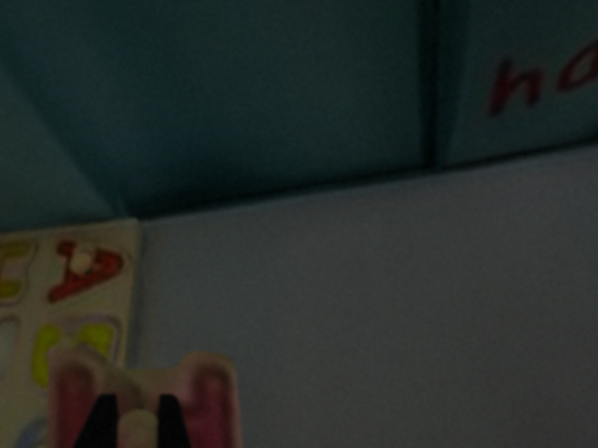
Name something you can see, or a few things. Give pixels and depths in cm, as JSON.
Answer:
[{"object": "letter", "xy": [83, 258], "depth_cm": 22.9}]

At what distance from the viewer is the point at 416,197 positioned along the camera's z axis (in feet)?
0.773

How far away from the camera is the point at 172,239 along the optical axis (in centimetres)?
24.6

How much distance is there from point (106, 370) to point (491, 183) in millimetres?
171

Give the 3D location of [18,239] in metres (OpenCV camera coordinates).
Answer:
(-0.142, 0.008, 0.256)

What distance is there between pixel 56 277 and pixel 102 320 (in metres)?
0.036

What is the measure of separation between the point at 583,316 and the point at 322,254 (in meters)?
0.087

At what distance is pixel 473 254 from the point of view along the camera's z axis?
0.219m

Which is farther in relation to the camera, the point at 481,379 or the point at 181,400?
the point at 481,379

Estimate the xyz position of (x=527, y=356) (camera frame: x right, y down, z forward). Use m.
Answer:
(0.071, 0.043, 0.198)

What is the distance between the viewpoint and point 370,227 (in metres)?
0.232

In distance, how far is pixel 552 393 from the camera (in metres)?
0.192

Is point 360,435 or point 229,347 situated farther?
point 229,347

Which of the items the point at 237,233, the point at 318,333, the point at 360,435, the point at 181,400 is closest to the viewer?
the point at 181,400

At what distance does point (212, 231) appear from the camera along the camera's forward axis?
0.245 meters

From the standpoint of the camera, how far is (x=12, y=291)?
0.239 m

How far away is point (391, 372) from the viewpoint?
0.202 metres

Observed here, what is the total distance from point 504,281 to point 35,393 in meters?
0.185
